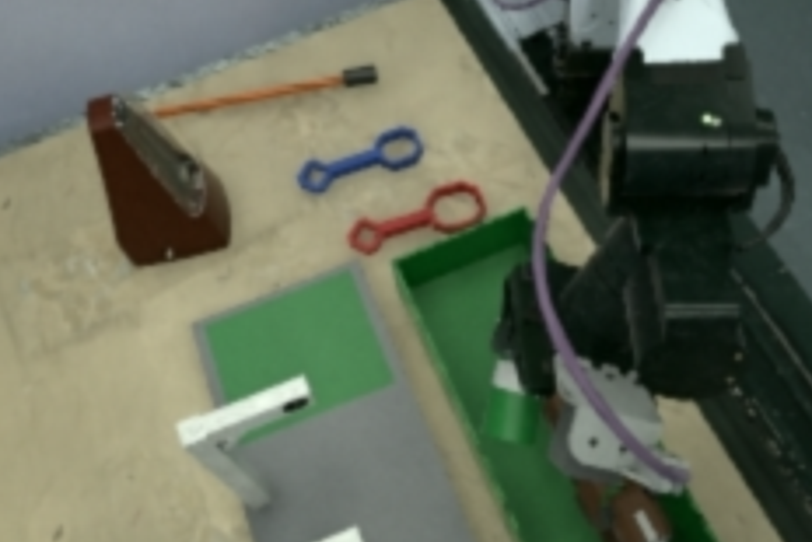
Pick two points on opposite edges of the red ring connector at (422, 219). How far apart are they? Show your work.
Actual span ≈ 14.4 cm
Endpoints: (351, 248), (482, 196)
Apparent span = √((482 - 351)² + (248 - 196)²) = 141 px
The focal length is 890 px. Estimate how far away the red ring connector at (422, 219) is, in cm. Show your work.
Distance = focal length × actual span / apparent span = 890 × 14.4 / 141 = 90.9 cm
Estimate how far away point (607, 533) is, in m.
0.728
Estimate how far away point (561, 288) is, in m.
0.598
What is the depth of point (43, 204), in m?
0.969
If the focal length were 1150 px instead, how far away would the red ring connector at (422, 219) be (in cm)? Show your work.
Distance = focal length × actual span / apparent span = 1150 × 14.4 / 141 = 117.4 cm
